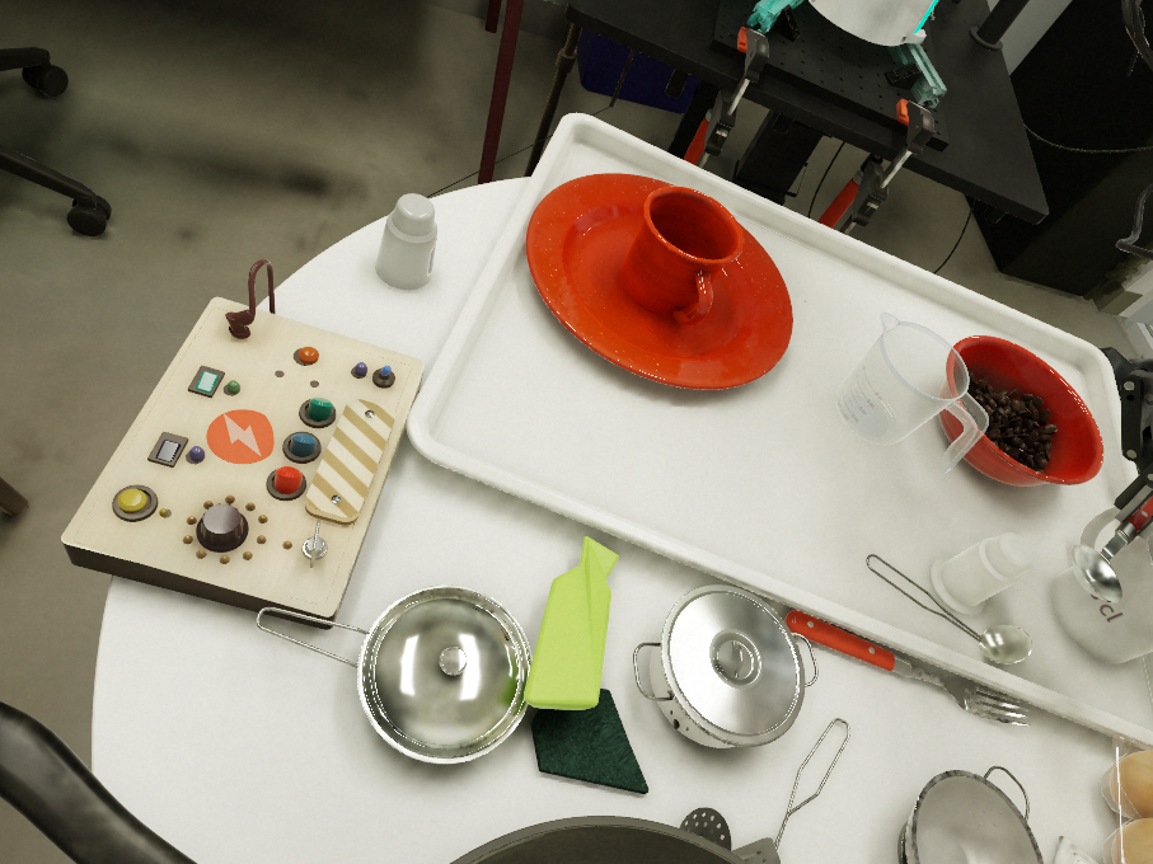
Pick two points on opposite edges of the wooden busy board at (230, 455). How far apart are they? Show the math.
Physical size: about 15.2 cm
Edge pixels: (134, 421), (376, 508)
Size in the image = sqrt((376 - 134)^2 + (508 - 421)^2) = 257 px
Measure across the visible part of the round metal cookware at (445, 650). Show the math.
Physical size: about 9.5 cm
Edge pixels: (445, 587), (445, 758)
Size in the image = 758 - 587 = 171 px
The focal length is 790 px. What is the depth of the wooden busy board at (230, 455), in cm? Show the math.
Depth = focal length * physical size / size in the image = 790 * 15.2 / 257 = 46.7 cm
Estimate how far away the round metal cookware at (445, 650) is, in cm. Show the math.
Depth = focal length * physical size / size in the image = 790 * 9.5 / 171 = 43.9 cm
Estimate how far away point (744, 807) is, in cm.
48.8
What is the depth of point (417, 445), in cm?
52.4
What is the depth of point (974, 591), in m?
0.607
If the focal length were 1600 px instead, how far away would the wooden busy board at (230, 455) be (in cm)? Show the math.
Depth = focal length * physical size / size in the image = 1600 * 15.2 / 257 = 94.6 cm
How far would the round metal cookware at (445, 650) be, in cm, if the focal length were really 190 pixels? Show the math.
Depth = focal length * physical size / size in the image = 190 * 9.5 / 171 = 10.6 cm
